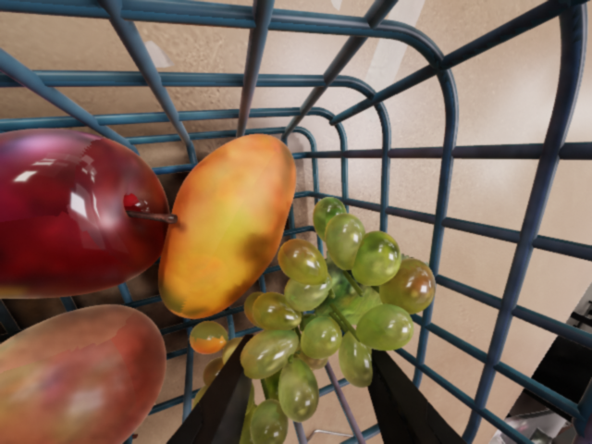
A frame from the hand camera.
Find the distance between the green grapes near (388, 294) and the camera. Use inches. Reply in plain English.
3.5 inches.
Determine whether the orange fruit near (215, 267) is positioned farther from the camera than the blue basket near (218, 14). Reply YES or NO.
YES
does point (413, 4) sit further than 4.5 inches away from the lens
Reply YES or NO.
YES
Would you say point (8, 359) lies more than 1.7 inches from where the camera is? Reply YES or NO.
YES
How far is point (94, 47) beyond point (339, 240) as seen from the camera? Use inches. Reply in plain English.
By about 1.0 inches.
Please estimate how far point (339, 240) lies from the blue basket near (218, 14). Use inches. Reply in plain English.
It's about 2.9 inches.
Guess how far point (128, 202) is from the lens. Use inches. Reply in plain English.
Somewhere near 4.0 inches.
